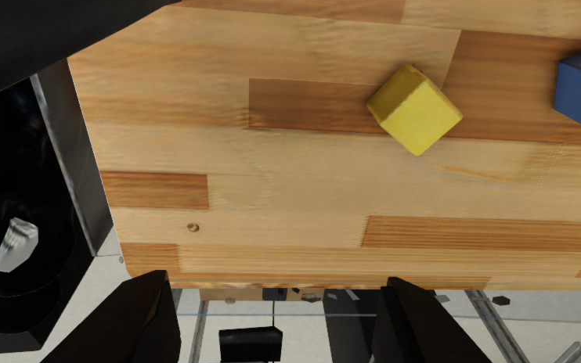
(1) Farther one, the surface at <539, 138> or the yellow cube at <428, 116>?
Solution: surface at <539, 138>
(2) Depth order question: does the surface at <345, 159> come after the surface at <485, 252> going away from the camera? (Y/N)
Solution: N.
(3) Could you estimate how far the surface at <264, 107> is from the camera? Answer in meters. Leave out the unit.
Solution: 0.184
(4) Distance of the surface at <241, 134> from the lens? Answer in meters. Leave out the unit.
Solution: 0.192
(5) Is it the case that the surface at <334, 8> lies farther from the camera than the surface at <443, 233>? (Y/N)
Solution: N.
